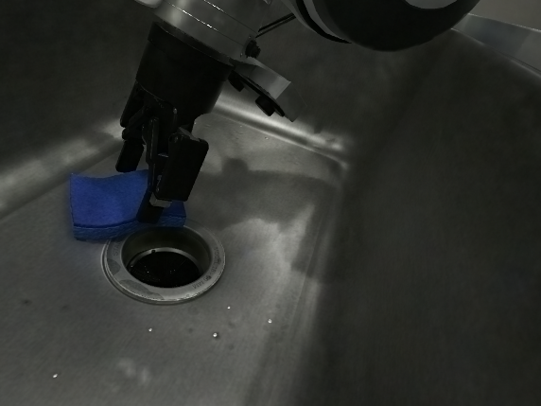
Find the distance between the surface at (467, 311) and the camera. Use mm. -> 153 mm
At what distance from the camera does the surface at (324, 121) appear? Use mm. -> 587 mm
Camera-to-surface at (388, 63) range? Use mm. -> 518 mm
Give me the direct distance from the surface at (278, 243) to the surface at (489, 79). Use mm. -> 231 mm
At what distance from the camera does the surface at (278, 243) appear? Use mm. -> 371 mm
How far does the camera sit from the surface at (489, 79)? Use mm. -> 254 mm
Say the depth of the surface at (429, 239). Use mm. -> 222 mm
Could you estimate how far the surface at (217, 314) is from the camera? Use mm. -> 281 mm
